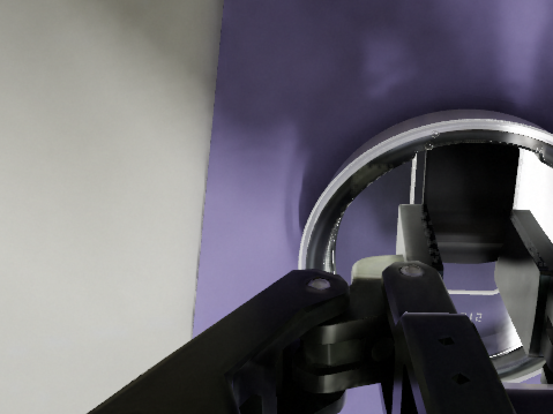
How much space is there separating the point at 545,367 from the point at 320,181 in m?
0.075

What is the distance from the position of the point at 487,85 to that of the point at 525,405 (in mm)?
89

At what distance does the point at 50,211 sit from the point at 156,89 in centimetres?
5.3

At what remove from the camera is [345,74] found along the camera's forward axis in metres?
0.159

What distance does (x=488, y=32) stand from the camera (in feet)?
0.490

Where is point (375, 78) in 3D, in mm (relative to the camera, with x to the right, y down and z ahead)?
(25, -32, 159)

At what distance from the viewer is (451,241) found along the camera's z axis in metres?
0.162

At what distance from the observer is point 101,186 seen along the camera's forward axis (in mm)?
189

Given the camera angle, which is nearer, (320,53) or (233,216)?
(320,53)

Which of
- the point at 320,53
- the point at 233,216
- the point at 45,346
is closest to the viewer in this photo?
the point at 320,53

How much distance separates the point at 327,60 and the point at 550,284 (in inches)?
2.93

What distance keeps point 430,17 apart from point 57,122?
10.3 centimetres

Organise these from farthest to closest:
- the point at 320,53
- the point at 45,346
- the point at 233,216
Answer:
the point at 45,346
the point at 233,216
the point at 320,53

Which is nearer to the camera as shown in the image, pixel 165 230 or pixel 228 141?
pixel 228 141

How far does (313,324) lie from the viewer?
0.375ft

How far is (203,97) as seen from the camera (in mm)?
171

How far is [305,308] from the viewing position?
0.112m

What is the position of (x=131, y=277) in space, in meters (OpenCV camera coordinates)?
(-0.045, 0.022, 0.205)

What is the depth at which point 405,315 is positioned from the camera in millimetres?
101

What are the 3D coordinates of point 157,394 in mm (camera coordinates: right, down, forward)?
(-17, 26, 92)

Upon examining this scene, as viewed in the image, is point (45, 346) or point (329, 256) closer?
point (329, 256)

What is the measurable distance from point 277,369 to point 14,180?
0.111 metres

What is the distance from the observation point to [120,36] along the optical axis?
0.166 metres
